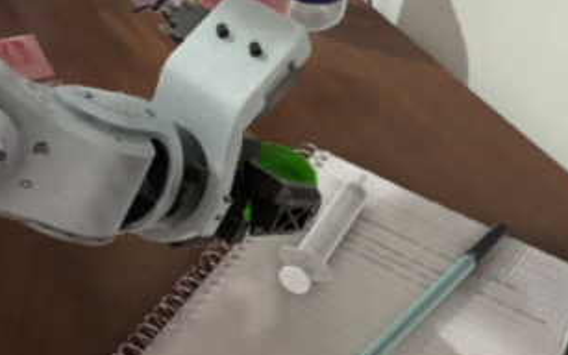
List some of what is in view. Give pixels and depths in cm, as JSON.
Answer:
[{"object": "teal pen", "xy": [396, 330], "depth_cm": 53.4}, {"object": "clear plastic syringe", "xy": [333, 222], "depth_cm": 57.6}]

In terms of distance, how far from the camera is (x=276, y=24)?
1.413 feet

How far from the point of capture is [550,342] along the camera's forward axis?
21.73 inches

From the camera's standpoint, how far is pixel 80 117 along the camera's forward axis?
35.2 cm

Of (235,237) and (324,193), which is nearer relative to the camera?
(235,237)

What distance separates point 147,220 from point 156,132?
39 millimetres

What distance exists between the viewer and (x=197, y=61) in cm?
42.7

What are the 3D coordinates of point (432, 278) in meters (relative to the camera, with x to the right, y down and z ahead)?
(0.091, 0.062, 0.579)

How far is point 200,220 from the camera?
0.42 meters

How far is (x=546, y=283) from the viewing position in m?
0.59

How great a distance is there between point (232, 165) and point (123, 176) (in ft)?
0.26

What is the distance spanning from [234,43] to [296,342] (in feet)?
0.62

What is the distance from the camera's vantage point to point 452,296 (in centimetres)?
57.0

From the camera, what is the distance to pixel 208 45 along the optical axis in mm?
431

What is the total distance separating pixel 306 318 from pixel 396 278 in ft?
0.22

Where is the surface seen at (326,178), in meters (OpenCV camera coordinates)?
(0.029, 0.001, 0.634)

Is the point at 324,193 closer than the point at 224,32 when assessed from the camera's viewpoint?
No
